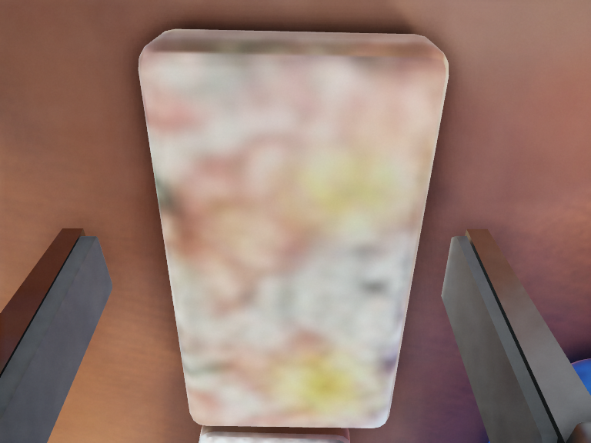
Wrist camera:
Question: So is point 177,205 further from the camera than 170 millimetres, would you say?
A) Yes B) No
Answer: B)

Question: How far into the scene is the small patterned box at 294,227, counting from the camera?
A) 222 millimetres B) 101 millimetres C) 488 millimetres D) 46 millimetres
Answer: B)

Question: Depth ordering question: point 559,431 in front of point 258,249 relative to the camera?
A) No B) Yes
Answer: B)

